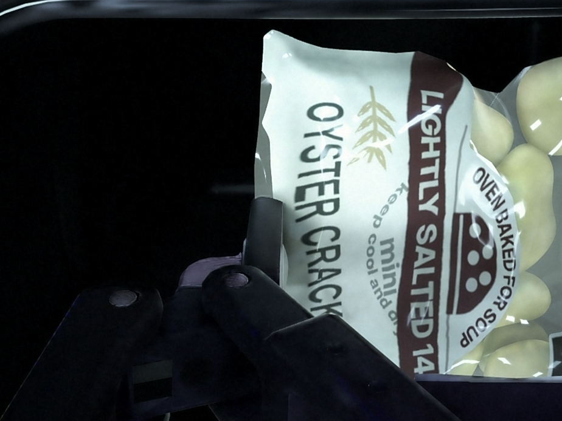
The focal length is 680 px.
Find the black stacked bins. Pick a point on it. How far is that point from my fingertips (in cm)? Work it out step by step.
Where the fingertips would meet: pixel (428, 218), depth ≈ 17.2 cm
Black stacked bins: pixel (102, 86), depth ≈ 21.8 cm
Forward = object depth - fingertip depth = 21.8 - 17.2 = 4.6 cm
Right of the fingertips ≈ -9.7 cm
Down from the fingertips ≈ -4.1 cm
Distance = √(forward² + right² + down²) = √(4.6² + (-9.7)² + (-4.1)²) = 11.5 cm
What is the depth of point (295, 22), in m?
0.27
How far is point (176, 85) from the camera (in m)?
0.28
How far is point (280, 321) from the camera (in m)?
0.11
